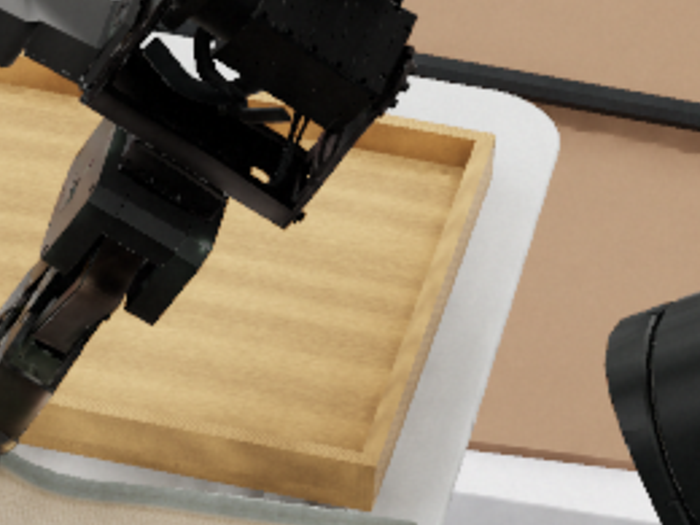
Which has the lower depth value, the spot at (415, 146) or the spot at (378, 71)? The spot at (378, 71).
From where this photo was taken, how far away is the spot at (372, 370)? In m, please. The camera is 2.45 m from the spot at (372, 370).
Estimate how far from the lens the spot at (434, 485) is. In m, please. Approximately 2.40 m.
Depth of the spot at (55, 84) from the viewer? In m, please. Approximately 2.61 m.
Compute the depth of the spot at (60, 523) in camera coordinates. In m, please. Somewhere near 2.30 m.
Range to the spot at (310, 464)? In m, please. It's roughly 2.38 m from the lens.
